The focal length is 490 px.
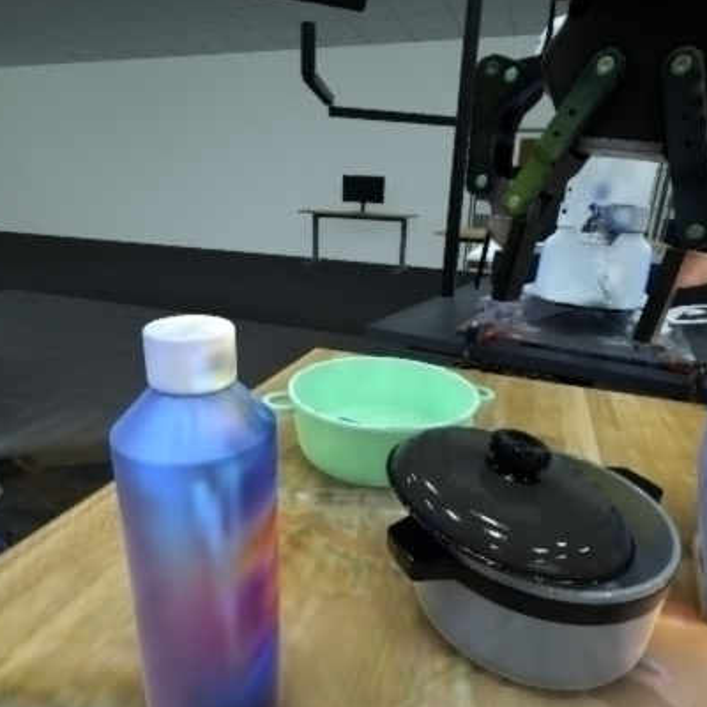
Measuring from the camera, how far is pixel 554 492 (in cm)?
22.4

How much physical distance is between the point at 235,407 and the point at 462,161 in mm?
919

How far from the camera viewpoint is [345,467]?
0.350 meters

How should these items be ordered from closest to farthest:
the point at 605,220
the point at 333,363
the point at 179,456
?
the point at 179,456 < the point at 333,363 < the point at 605,220

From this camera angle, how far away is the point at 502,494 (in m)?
0.213

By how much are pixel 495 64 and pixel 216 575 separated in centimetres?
22.9

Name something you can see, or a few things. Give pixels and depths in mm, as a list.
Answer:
- bottle (198, 695): 162 mm
- black pot lid (566, 538): 194 mm

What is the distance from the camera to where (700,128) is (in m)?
0.168

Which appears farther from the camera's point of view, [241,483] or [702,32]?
[702,32]

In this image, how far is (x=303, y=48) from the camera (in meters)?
0.664

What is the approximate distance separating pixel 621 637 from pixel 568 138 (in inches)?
8.02

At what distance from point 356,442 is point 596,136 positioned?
0.226 metres

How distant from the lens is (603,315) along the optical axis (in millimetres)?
808

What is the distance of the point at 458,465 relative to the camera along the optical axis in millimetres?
230

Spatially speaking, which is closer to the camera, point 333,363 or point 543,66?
point 543,66

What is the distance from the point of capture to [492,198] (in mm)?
227

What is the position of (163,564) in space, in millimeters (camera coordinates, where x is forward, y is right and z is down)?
(146, -57, 64)

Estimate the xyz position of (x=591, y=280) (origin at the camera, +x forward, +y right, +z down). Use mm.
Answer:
(687, 334, -102)
